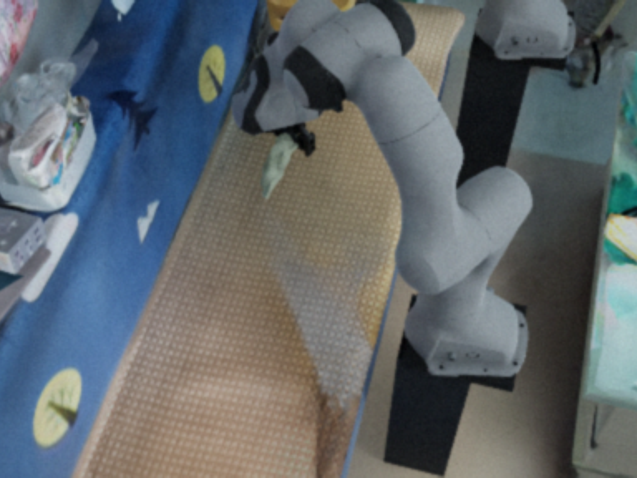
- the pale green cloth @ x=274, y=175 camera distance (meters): 2.08
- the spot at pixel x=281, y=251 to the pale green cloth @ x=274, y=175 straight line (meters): 0.17
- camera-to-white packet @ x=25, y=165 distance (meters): 1.48
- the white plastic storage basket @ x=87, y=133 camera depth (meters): 1.68
